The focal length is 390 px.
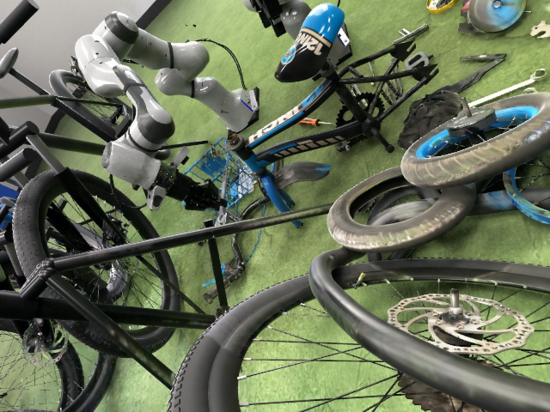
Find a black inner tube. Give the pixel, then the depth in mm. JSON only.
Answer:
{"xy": [515, 388], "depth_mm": 339}

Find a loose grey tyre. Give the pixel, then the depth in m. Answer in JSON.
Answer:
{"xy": [425, 222], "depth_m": 0.723}

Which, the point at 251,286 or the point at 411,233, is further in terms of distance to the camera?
the point at 251,286

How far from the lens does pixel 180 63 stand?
1.413 meters

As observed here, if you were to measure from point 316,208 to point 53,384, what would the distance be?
1.631 metres

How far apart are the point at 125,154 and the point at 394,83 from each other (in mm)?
804

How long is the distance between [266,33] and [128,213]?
45.39 inches

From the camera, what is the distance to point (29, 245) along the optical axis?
3.072ft

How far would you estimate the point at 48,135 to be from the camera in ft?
3.820

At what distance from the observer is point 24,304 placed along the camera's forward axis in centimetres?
73.7

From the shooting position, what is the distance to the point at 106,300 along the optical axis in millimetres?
1559

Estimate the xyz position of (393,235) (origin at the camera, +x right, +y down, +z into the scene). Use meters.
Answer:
(0.224, 0.056, 0.736)

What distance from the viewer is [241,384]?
1.072 metres

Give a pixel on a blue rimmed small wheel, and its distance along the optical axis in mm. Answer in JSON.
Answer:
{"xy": [425, 170], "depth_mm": 736}

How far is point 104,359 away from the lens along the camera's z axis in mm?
1493

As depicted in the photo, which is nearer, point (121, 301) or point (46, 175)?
point (46, 175)

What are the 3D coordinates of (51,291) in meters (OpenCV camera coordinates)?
(-0.529, 0.203, 0.922)

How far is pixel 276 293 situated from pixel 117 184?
80.13 inches

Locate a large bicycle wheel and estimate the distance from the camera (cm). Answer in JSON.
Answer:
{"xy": [453, 325], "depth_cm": 46.1}

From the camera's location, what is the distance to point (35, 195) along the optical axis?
1.033 metres

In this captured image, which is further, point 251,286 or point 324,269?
point 251,286

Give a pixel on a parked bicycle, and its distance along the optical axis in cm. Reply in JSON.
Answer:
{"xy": [31, 230], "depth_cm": 95.6}
